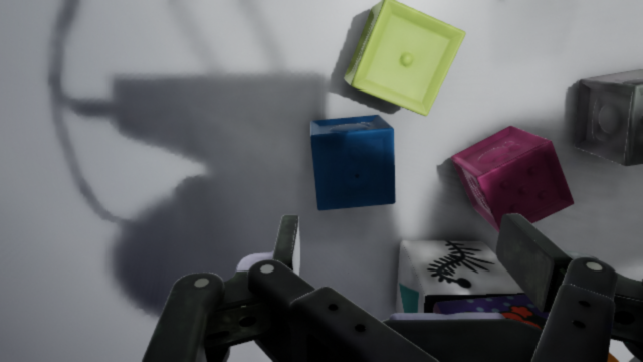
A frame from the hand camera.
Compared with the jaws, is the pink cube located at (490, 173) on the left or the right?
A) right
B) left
A
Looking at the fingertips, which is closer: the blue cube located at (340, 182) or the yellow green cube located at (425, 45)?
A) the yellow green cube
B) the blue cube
B
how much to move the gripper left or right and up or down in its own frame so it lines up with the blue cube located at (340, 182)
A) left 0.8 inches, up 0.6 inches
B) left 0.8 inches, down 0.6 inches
B
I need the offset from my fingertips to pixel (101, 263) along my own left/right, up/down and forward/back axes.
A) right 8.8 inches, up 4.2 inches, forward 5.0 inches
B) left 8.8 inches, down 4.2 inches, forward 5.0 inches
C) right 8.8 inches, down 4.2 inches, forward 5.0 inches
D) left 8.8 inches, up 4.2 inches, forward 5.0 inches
B
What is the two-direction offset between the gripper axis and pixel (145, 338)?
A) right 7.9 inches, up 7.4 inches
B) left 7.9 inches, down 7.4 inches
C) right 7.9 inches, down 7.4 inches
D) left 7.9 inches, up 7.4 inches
B
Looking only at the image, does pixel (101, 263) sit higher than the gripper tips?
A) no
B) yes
A
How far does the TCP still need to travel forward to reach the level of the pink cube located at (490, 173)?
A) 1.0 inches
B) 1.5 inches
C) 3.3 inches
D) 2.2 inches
C
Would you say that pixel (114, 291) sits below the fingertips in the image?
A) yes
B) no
A
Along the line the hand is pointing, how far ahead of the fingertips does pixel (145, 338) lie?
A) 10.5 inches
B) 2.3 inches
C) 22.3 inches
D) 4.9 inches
D
